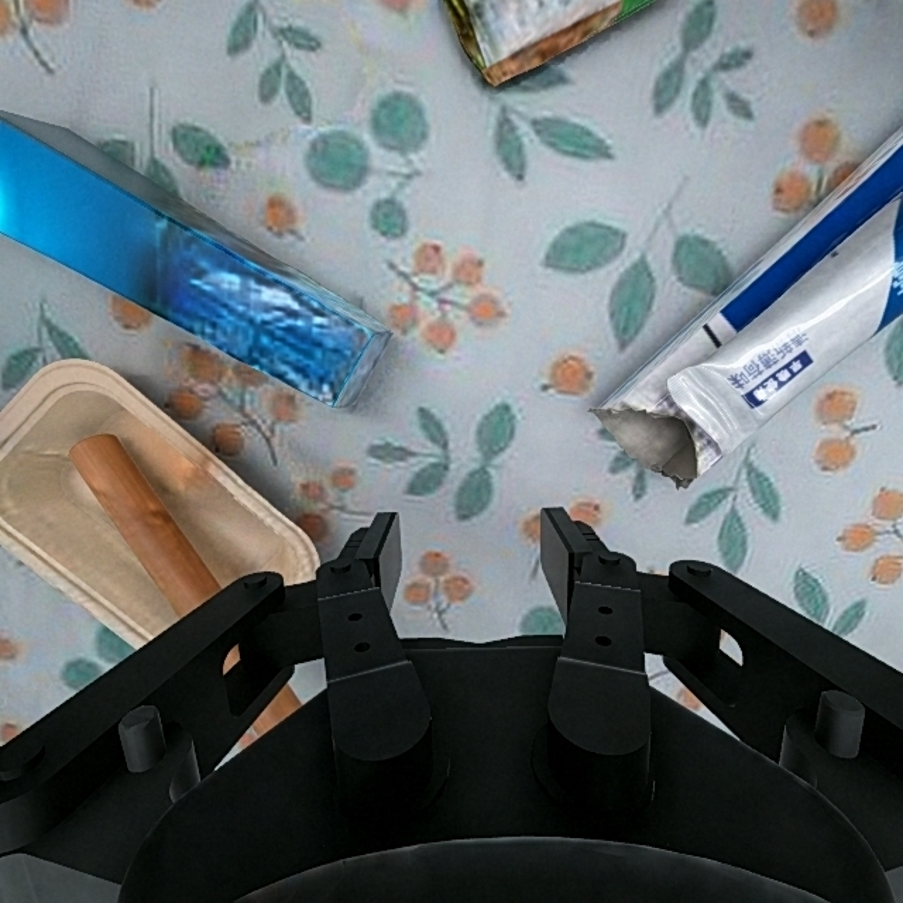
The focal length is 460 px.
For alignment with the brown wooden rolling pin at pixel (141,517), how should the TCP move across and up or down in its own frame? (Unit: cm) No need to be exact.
left 18 centimetres, down 3 centimetres
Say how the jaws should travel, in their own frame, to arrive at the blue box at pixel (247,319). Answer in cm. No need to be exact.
left 11 centimetres, up 8 centimetres, forward 9 centimetres
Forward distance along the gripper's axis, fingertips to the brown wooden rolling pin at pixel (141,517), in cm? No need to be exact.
10 centimetres
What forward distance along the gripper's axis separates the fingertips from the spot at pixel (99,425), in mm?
129 millimetres
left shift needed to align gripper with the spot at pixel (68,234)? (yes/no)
yes
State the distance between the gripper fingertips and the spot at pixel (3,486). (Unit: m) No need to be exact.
0.28 metres
